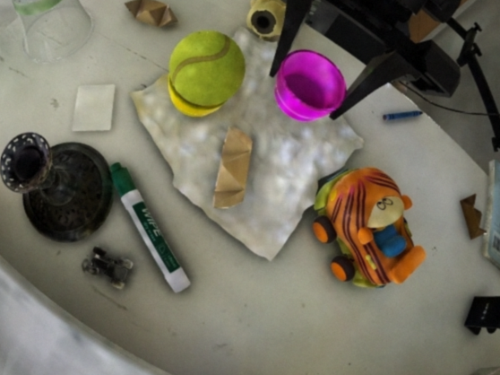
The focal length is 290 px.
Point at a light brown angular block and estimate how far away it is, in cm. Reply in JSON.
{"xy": [238, 164], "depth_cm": 24.3}
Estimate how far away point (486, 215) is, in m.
0.34
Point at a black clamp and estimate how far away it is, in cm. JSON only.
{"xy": [493, 318], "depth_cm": 23.5}
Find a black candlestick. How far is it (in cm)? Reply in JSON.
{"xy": [59, 179], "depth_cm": 19.6}
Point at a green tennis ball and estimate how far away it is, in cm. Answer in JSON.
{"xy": [215, 63], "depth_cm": 20.1}
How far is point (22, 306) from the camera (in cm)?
13.7
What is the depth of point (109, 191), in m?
0.24
